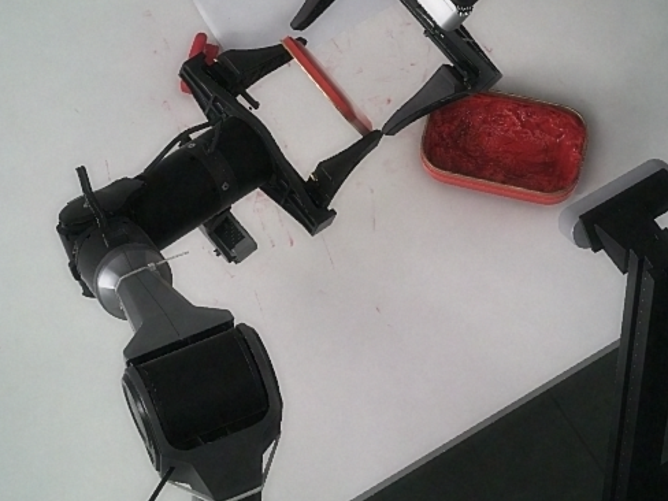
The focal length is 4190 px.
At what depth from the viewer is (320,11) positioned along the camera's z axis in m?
3.16

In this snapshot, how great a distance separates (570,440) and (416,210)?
2.522ft

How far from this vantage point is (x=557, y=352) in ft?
10.99

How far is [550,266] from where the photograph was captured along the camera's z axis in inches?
133.04

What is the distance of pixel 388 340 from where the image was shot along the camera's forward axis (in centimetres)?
335.7

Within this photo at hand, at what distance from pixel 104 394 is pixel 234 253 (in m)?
0.21

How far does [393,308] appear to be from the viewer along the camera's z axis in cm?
336.8

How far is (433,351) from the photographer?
3.35 meters

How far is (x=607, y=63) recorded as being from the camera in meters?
3.45

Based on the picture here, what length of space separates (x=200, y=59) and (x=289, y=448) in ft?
1.13

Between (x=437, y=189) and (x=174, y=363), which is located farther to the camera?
(x=437, y=189)

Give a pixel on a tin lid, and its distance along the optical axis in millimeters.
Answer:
[319, 74], 3107 millimeters

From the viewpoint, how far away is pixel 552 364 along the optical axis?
3.35m

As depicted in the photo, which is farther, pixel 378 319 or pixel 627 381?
pixel 378 319

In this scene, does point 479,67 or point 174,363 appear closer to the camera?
point 174,363

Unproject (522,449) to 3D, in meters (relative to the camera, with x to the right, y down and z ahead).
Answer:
(0.185, 0.196, 4.116)

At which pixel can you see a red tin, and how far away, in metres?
[486,123], 3.425 metres

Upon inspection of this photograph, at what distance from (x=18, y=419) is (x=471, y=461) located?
86.9 cm

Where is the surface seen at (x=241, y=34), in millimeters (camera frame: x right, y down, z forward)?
(-76, -178, 3464)
